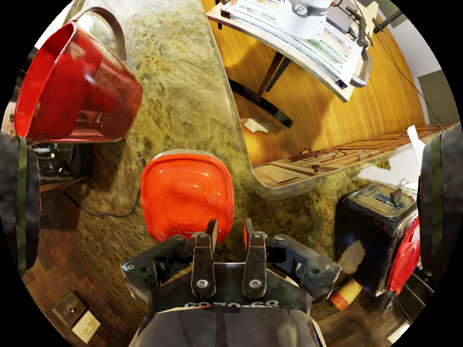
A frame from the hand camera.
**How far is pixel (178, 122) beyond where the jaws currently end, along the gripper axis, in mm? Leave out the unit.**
173

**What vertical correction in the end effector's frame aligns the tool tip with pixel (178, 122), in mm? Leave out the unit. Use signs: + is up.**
146

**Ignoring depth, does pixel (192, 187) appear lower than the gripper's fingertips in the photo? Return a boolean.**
False

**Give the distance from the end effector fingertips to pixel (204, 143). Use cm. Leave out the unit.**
20.6

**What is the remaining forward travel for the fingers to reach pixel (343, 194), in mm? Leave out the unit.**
167

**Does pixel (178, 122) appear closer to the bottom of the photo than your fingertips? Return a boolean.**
False

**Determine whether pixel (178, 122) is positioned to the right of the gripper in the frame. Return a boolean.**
False

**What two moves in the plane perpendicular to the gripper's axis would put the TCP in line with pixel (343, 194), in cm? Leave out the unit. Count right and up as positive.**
(28.1, -1.6)

